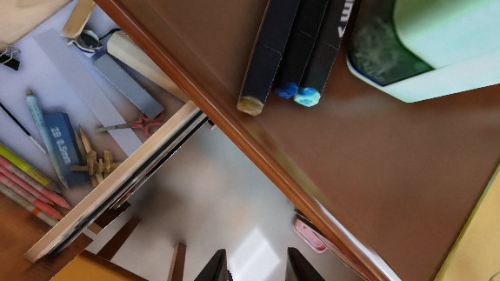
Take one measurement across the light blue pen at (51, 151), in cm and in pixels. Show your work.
Physical size ≈ 14.1 cm
Edge pixels: (27, 89), (66, 187)
Size in pixels = √((66 - 27)² + (187 - 89)²) = 105 px
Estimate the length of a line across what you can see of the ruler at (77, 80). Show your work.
Physical size ≈ 2.9 cm
Edge pixels: (71, 86), (87, 73)
Size in pixels = √((87 - 71)² + (86 - 73)²) = 21 px
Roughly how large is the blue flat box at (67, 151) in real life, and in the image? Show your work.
Physical size ≈ 10.2 cm
Edge pixels: (54, 113), (79, 183)
Size in pixels = √((79 - 54)² + (183 - 113)²) = 74 px
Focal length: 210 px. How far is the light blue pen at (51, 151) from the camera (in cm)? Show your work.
Depth = focal length × physical size / size in pixels = 210 × 14.1 / 105 = 28.2 cm
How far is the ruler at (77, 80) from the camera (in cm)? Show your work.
Depth = focal length × physical size / size in pixels = 210 × 2.9 / 21 = 29.0 cm
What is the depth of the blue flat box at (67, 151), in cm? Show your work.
Depth = focal length × physical size / size in pixels = 210 × 10.2 / 74 = 28.9 cm
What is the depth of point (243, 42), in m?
0.113
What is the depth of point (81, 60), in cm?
30.5
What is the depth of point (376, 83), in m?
0.131
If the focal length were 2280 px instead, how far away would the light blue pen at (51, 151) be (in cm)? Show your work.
Depth = focal length × physical size / size in pixels = 2280 × 14.1 / 105 = 306.2 cm
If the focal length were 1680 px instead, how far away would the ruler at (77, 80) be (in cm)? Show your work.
Depth = focal length × physical size / size in pixels = 1680 × 2.9 / 21 = 232.0 cm
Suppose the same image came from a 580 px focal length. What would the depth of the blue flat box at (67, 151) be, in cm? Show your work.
Depth = focal length × physical size / size in pixels = 580 × 10.2 / 74 = 79.9 cm
